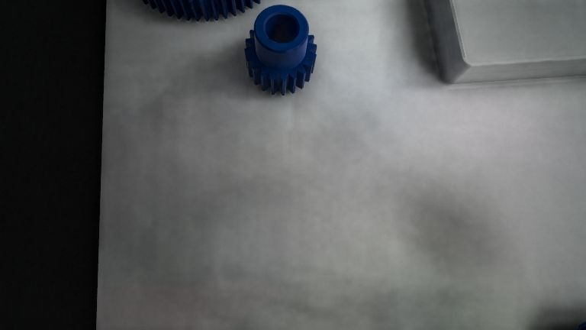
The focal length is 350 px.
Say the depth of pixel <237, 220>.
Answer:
About 106 mm
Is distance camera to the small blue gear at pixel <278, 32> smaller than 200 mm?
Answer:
Yes
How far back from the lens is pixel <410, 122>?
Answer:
About 116 mm
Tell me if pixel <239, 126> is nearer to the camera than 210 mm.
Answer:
Yes
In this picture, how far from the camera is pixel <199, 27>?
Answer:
About 121 mm
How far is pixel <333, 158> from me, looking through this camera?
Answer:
About 112 mm
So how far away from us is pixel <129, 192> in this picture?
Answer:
About 107 mm
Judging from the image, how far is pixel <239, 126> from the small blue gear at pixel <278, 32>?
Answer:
About 31 mm
